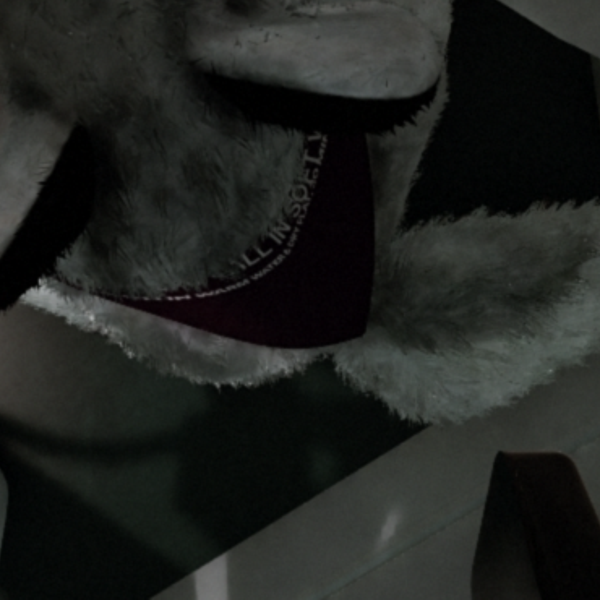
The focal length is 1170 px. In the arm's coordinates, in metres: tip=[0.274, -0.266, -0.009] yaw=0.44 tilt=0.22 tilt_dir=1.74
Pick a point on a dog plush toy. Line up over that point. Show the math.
Dog plush toy: pixel (210, 197)
Spot straight below the gripper: (79, 279)
Error right in the image ~ 0.018 m
Error up in the image ~ 0.017 m
Image right, in the arm's axes = (cos(yaw), sin(yaw)) = (cos(0.44), sin(0.44)) = (0.905, 0.426)
Image up, in the arm's axes = (-sin(yaw), cos(yaw)) = (-0.426, 0.905)
Move = error right * image right + error up * image up = 0.018 * (0.905, 0.426) + 0.017 * (-0.426, 0.905) = (0.009, 0.023) m
Target = tip + move = (0.274, -0.266) + (0.009, 0.023) = (0.283, -0.243) m
Distance to move = sqrt(0.009**2 + 0.023**2) = 0.025 m
Lined up before the move (within 0.02 m)? 0.025 >= 0.02, so no
